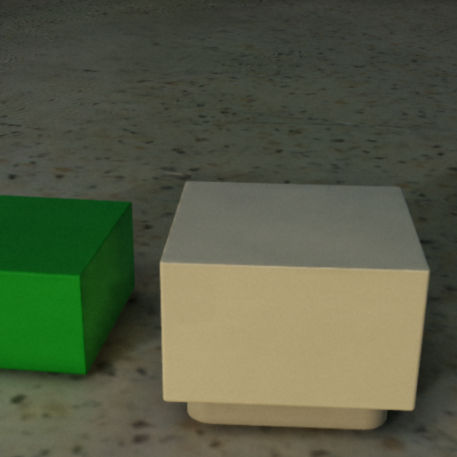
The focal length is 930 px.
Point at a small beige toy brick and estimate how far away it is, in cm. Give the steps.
Location: (306, 322)
Edges: (160, 302), (425, 309)
Apparent span = sqrt((425 - 160)^2 + (309 - 302)^2) = 265 px
Real span ≈ 3.2 cm
Depth = focal length * real span / apparent span = 930 * 3.2 / 265 = 11.2 cm
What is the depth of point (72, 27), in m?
0.417
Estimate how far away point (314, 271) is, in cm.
10.9
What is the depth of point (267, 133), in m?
0.257
